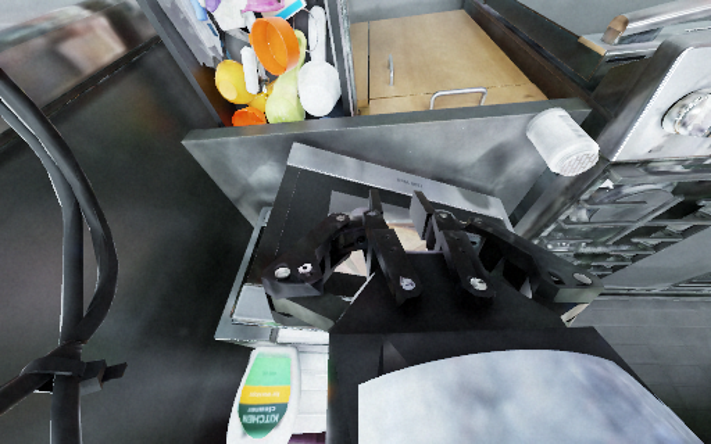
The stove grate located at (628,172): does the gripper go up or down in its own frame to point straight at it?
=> down
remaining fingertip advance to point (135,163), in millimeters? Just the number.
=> 174
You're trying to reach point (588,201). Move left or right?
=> right
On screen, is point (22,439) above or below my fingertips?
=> below
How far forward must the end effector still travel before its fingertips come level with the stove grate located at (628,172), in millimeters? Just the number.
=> 155
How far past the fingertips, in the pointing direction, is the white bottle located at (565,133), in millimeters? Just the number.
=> 166
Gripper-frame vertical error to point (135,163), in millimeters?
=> down: 21
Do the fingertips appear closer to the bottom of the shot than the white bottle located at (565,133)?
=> yes
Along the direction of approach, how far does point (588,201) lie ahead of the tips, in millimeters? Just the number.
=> 179
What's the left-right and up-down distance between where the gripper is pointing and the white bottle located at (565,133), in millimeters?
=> right: 260 / up: 22
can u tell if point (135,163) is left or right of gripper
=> left
